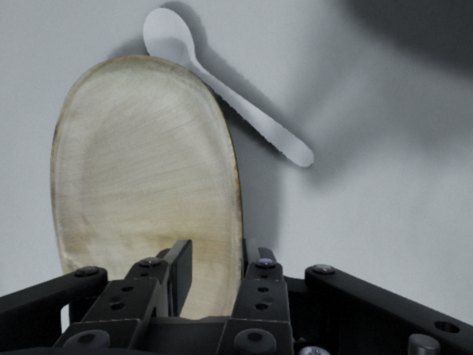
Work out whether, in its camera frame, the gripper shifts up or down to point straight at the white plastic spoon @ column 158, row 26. up
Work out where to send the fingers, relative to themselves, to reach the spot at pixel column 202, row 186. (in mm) 15 millimetres left, 29 millimetres up, 71 millimetres forward
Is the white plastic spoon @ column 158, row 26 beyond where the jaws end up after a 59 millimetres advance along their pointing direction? yes
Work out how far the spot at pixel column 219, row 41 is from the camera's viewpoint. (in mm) 207 millimetres
